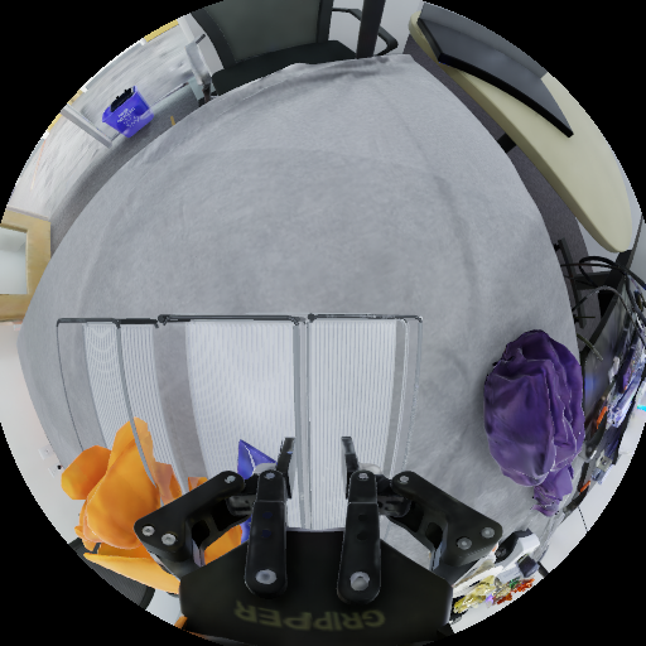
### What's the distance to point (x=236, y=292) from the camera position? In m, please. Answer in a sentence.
Point (x=236, y=292) sits 0.174 meters from the camera.

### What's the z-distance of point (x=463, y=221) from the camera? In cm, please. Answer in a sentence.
Point (x=463, y=221) sits 17.1 centimeters from the camera.

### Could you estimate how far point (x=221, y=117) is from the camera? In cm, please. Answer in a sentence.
Point (x=221, y=117) lies at roughly 15.9 centimeters from the camera.

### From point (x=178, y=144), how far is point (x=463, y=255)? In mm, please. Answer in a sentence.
The 3D distance between point (x=178, y=144) and point (x=463, y=255) comes to 304 millimeters.

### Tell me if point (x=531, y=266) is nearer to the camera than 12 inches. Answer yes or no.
Yes

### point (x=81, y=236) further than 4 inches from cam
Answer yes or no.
Yes

